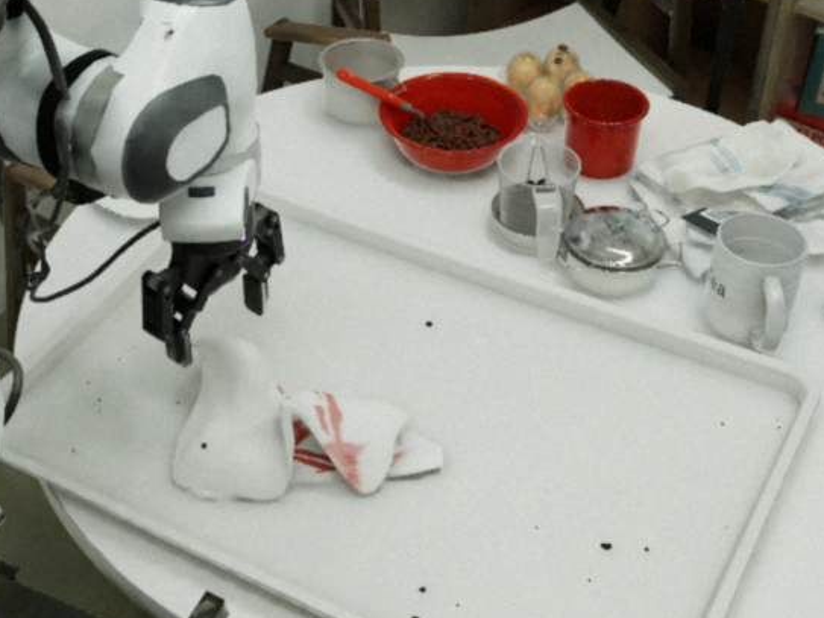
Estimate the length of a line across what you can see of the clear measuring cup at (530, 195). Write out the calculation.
Real size ~ 7.5 cm
Endpoints: (499, 188), (571, 205)
Size in the image = sqrt((571 - 499)**2 + (205 - 188)**2) = 74 px
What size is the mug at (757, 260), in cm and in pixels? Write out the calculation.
Real size ~ 12.3 cm
Endpoints: (737, 339), (769, 214)
Size in the image = sqrt((769 - 737)**2 + (339 - 214)**2) = 129 px
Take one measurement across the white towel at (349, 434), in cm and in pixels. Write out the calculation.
Real size ~ 22.3 cm
Endpoints: (189, 413), (441, 447)
Size in the image = sqrt((441 - 189)**2 + (447 - 413)**2) = 254 px
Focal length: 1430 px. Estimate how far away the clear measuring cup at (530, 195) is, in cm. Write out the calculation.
Distance = focal length * real size / size in the image = 1430 * 7.5 / 74 = 144.9 cm
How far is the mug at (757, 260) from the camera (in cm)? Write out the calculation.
Distance = focal length * real size / size in the image = 1430 * 12.3 / 129 = 136.3 cm
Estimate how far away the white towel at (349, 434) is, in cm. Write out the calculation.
Distance = focal length * real size / size in the image = 1430 * 22.3 / 254 = 125.5 cm
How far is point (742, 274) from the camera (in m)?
1.307
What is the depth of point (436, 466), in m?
1.224
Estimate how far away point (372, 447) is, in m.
1.212
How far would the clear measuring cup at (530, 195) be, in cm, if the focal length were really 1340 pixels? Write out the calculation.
Distance = focal length * real size / size in the image = 1340 * 7.5 / 74 = 135.8 cm
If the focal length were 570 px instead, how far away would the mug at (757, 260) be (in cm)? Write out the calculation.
Distance = focal length * real size / size in the image = 570 * 12.3 / 129 = 54.3 cm
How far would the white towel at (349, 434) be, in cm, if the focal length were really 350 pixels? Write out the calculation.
Distance = focal length * real size / size in the image = 350 * 22.3 / 254 = 30.7 cm
